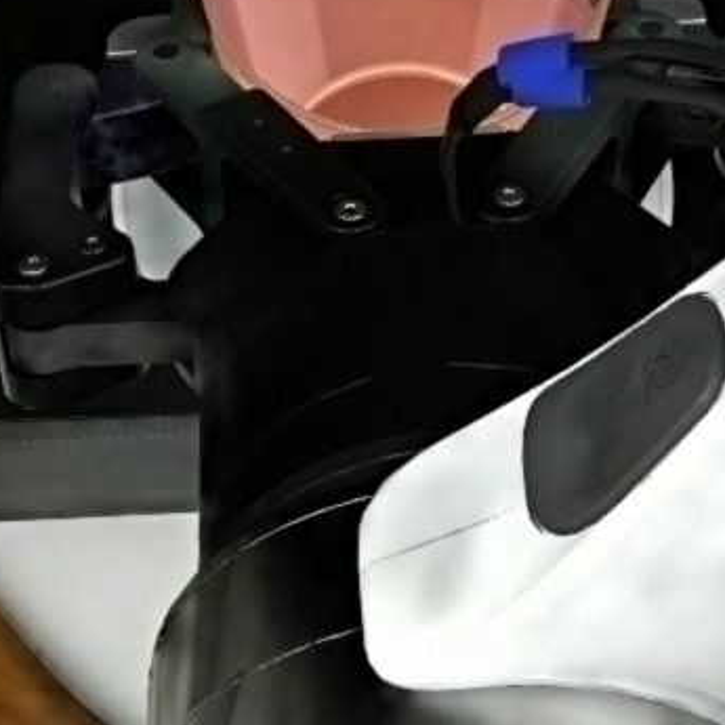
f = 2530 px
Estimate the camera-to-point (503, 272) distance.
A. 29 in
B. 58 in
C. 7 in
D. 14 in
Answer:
D
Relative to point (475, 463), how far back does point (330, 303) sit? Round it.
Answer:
2 in
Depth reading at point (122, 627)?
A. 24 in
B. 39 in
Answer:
A
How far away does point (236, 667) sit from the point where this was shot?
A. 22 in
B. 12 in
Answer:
B
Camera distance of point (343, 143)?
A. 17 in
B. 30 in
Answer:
A
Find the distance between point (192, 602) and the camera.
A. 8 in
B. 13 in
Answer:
B
